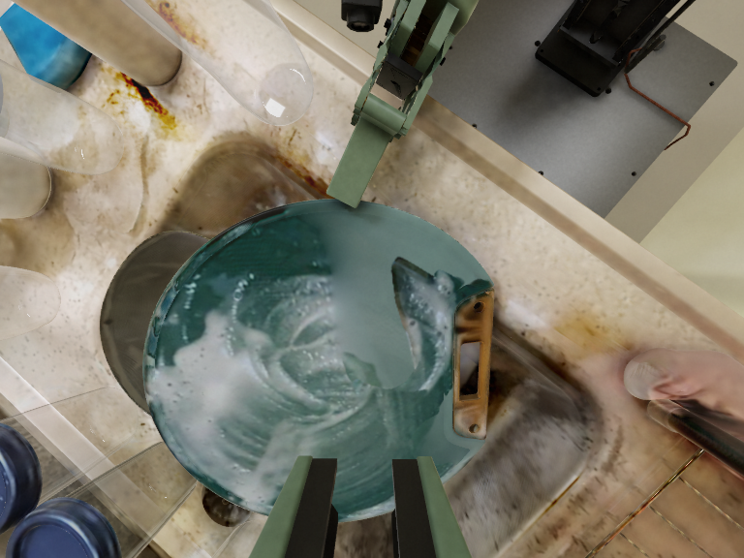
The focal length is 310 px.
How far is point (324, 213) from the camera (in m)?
0.225
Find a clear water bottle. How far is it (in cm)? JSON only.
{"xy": [59, 124], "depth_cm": 25.6}
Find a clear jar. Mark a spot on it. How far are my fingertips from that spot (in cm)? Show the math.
Where the fingertips would meet: at (364, 495), depth ≈ 9.3 cm
Clear jar: at (61, 440), depth ≈ 25.7 cm
Ahead = object depth - fingertip depth = 25.7 - 9.3 = 16.4 cm
Right of the fingertips ≈ -25.7 cm
Down from the fingertips ≈ 6.9 cm
Total distance = √(ahead² + right² + down²) = √(16.4² + (-25.7)² + 6.9²) = 31.3 cm
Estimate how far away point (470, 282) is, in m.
0.253
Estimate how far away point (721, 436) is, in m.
0.200
